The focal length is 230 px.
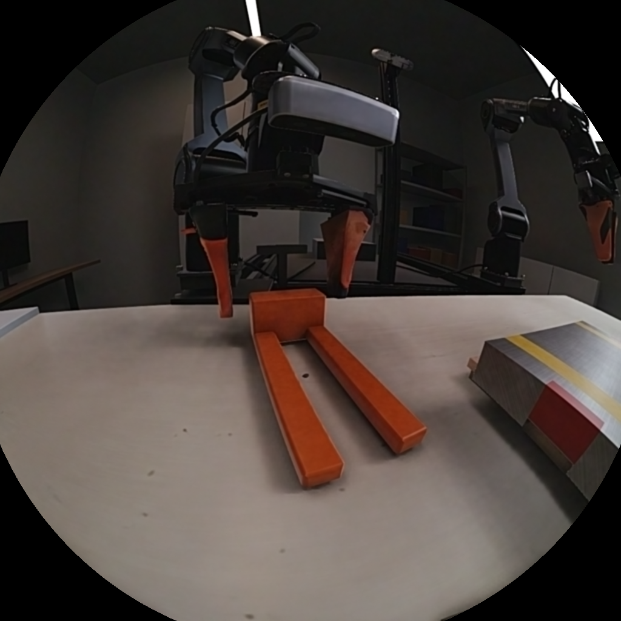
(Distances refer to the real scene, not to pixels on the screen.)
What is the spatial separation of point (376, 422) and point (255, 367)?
85 millimetres

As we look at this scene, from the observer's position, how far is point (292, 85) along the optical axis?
0.235 feet

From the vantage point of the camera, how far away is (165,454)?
0.074 metres

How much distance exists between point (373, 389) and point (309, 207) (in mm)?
139

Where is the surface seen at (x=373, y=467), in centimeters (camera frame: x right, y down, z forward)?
(2.6, 6.4, 7.7)

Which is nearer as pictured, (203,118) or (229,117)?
(203,118)

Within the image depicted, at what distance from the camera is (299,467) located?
67 millimetres

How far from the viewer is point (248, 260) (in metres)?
0.652

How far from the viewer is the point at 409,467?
2.96 inches

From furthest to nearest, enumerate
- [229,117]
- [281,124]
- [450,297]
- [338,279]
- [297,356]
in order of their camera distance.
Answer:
[229,117] → [450,297] → [338,279] → [297,356] → [281,124]

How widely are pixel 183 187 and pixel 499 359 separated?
0.711ft

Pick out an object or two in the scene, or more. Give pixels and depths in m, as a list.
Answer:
- pallet jack (305, 434): 0.081 m

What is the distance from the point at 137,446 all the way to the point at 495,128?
741 millimetres

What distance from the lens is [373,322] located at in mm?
224

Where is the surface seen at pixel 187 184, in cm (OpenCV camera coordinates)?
(-8.6, -8.9, 13.1)

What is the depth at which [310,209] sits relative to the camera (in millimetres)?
177

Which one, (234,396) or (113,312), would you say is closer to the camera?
(234,396)

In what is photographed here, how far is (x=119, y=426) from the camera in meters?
0.080
